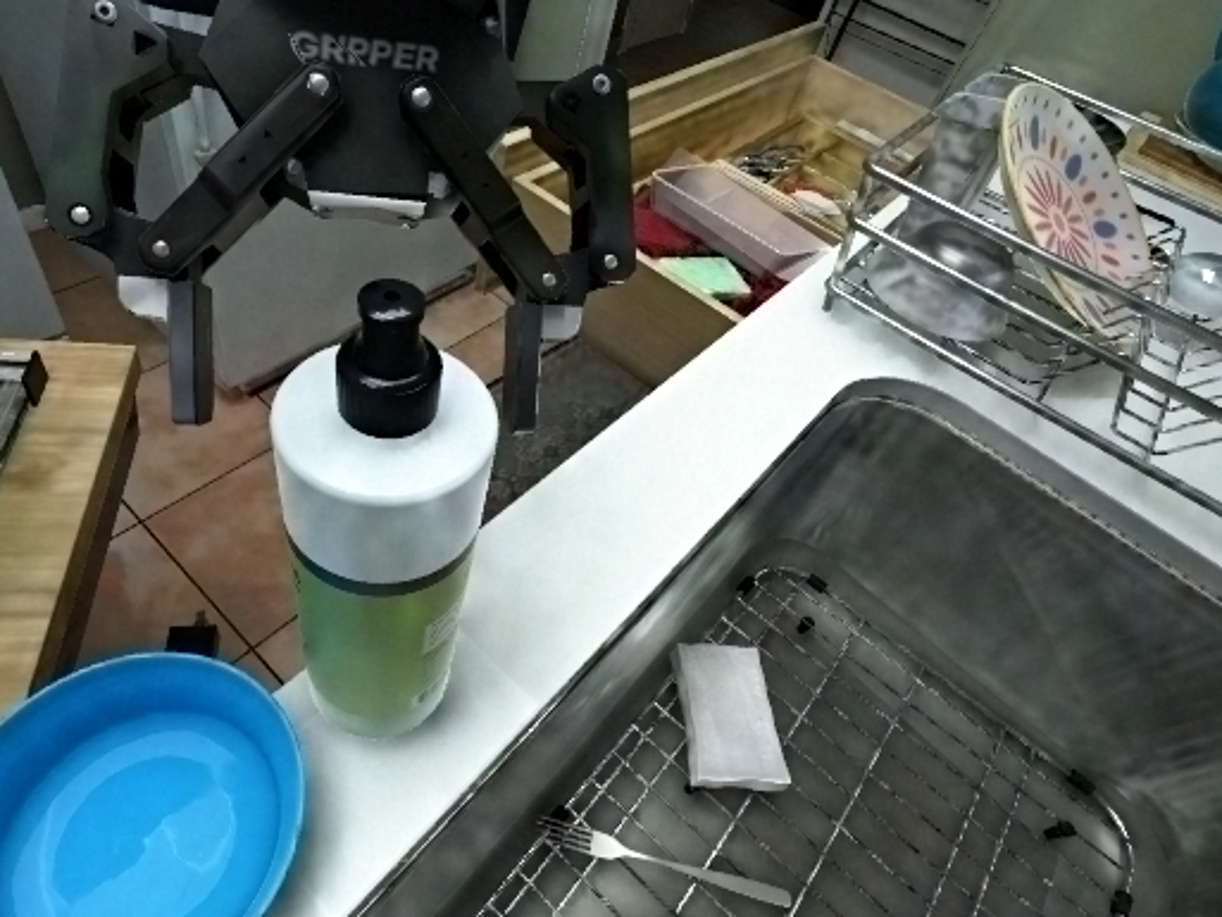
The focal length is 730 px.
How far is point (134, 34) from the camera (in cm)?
17.5
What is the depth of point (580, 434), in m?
1.71
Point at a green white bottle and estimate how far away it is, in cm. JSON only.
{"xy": [365, 537], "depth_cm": 19.3}
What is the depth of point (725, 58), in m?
1.04
